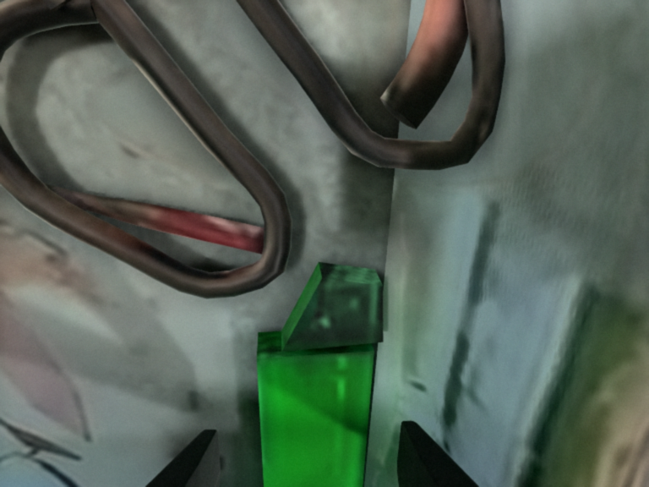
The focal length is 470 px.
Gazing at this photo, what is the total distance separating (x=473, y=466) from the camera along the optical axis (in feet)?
0.296

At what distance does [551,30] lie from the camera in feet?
0.213

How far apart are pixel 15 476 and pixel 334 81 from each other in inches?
4.79

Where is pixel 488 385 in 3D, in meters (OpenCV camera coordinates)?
(0.029, 0.025, 0.084)

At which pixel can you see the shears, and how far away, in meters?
(30,13), 0.070 meters

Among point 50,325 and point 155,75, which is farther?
point 50,325

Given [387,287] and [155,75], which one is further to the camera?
[387,287]

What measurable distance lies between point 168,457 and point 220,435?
15 millimetres

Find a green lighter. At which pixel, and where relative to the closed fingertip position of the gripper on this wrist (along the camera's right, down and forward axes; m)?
(309, 359), offset (0.000, -0.022, -0.008)

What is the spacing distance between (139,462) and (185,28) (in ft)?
0.337

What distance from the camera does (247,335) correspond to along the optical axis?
109 millimetres

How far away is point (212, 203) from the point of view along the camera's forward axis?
96 millimetres

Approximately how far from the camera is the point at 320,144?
94 millimetres

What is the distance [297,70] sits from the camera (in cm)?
7.4

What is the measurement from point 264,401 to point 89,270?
4.6 cm

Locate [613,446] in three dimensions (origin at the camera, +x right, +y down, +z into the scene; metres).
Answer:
(0.038, 0.026, 0.061)

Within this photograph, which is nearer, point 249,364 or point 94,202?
point 94,202

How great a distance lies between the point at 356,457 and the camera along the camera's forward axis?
0.361 feet

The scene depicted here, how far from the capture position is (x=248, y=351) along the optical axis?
4.34 inches
